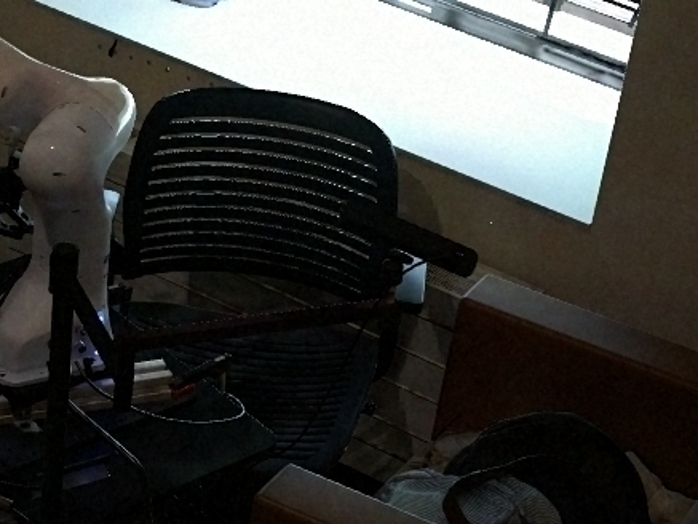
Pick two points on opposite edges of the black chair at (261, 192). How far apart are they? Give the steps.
Real size ≈ 45.9 cm
Opposite edges: (126, 183), (397, 201)
Size in the image = √((397 − 126)² + (201 − 183)²) = 272 px
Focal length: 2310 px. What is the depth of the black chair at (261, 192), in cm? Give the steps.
Distance = focal length × real size ÷ size in the image = 2310 × 45.9 ÷ 272 = 389.8 cm
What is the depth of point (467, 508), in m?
3.475
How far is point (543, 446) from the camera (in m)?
3.668
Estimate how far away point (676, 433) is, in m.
3.694
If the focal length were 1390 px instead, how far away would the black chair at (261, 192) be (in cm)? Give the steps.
Distance = focal length × real size ÷ size in the image = 1390 × 45.9 ÷ 272 = 234.6 cm
